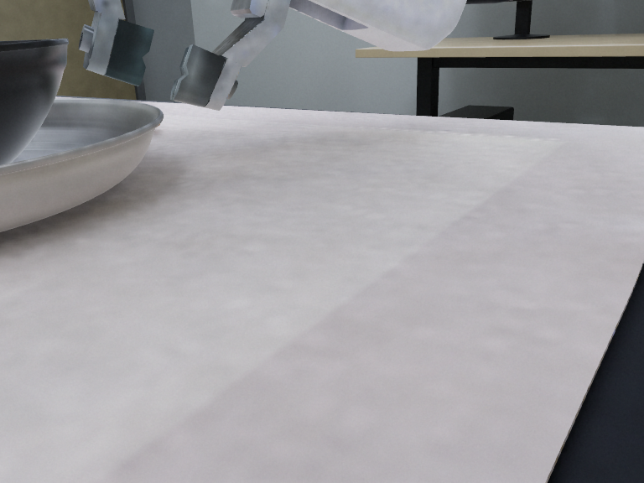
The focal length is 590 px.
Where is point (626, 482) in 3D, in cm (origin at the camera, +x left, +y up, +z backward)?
(-3.4, -2.7, -6.7)

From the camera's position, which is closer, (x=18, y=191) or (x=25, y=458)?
(x=25, y=458)

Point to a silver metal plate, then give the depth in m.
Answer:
[61,165], 0.141 m

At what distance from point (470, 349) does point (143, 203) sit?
113 mm

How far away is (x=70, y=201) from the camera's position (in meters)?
0.153

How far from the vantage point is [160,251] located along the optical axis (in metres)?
0.133

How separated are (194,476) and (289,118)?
0.849 ft

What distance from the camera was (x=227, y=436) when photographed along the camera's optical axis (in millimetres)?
73

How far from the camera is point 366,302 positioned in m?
0.106

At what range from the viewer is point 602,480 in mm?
68

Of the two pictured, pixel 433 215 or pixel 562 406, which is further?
pixel 433 215

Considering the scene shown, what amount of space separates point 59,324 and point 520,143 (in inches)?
7.16

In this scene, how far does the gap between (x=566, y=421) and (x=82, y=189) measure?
12.7 centimetres

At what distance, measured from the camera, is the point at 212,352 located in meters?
0.092

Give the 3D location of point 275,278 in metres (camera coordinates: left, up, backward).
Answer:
(0.009, -0.007, -0.117)

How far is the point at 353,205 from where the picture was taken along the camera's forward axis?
0.528ft

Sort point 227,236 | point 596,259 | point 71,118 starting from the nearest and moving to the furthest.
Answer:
point 596,259, point 227,236, point 71,118

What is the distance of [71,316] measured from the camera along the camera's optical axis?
0.105 metres
